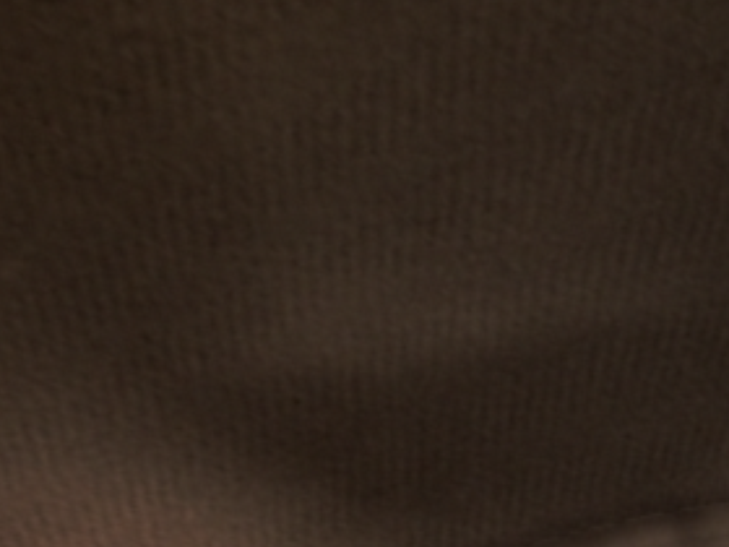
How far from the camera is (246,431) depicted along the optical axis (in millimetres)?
123

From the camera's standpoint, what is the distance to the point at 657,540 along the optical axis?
13.6cm

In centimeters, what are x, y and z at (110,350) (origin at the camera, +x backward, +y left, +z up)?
(-11.4, 1.9, -0.6)

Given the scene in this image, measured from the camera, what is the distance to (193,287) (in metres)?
0.109

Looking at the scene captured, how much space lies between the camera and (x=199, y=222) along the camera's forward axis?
0.104 meters

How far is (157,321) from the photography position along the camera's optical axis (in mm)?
112

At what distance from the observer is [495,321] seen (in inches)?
4.53

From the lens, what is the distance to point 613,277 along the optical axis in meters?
0.112

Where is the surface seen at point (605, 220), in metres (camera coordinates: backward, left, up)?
(-0.107, -0.018, 0.004)

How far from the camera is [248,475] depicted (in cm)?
12.8

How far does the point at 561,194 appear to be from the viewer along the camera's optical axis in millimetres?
105
